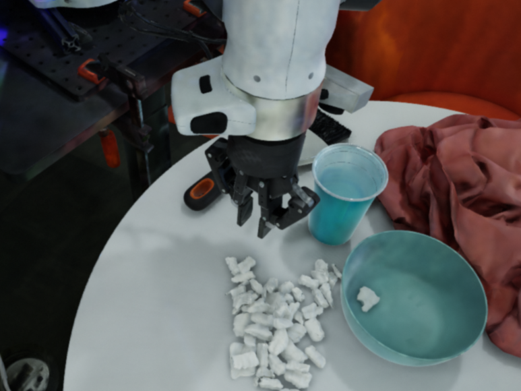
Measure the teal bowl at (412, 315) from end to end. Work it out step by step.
Actual size ~ 17.5 cm
Edges: (341, 298), (486, 298)
Size in the image = 486 - 341 = 145 px
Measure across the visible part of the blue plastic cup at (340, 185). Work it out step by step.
Actual size ~ 13.4 cm
Edges: (309, 231), (366, 148)
Size in the image = sqrt((366 - 309)**2 + (231 - 148)**2) = 101 px
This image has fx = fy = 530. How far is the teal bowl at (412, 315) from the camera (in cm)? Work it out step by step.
Distance = focal length * actual size / size in the image = 530 * 17.5 / 145 = 64.0 cm
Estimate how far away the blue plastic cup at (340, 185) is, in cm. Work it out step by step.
Distance = focal length * actual size / size in the image = 530 * 13.4 / 101 = 70.3 cm
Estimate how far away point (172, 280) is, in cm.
67.4
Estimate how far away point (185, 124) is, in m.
0.447
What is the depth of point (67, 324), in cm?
142.2
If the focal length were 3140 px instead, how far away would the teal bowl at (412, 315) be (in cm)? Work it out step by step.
Distance = focal length * actual size / size in the image = 3140 * 17.5 / 145 = 379.0 cm
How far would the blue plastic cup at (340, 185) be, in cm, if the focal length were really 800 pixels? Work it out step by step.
Distance = focal length * actual size / size in the image = 800 * 13.4 / 101 = 106.1 cm
